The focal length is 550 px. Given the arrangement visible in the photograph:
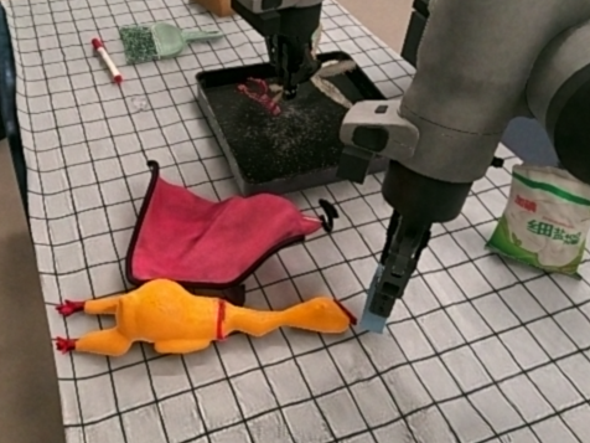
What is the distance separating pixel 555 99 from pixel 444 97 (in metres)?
0.082

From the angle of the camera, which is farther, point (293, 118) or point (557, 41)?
point (293, 118)

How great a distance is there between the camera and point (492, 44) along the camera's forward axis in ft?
1.373

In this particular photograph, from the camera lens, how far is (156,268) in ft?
2.107

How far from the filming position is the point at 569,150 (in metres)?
0.390

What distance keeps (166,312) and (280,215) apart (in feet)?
0.560

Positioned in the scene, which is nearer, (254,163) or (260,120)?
(254,163)

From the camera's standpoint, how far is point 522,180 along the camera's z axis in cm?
65.9

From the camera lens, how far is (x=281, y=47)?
807 mm

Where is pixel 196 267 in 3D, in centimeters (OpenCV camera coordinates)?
(-11.7, 5.4, 64.8)

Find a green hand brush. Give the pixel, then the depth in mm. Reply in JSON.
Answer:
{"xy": [170, 46], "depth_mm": 983}

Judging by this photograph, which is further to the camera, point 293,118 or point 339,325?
point 293,118

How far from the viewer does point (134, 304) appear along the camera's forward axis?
56.5 cm

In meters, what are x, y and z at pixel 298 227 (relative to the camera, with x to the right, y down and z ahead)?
(0.002, 0.007, 0.635)

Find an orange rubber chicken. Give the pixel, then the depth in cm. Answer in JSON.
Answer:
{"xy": [195, 328], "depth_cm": 58.2}

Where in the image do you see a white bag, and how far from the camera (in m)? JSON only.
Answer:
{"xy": [560, 221], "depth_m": 0.661}

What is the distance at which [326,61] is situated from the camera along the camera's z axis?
3.214ft

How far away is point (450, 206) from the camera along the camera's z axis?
0.507 metres

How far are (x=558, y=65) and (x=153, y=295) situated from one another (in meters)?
0.413

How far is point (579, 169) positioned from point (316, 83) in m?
0.528

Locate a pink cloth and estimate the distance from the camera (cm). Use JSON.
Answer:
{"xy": [176, 251], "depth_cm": 67.0}
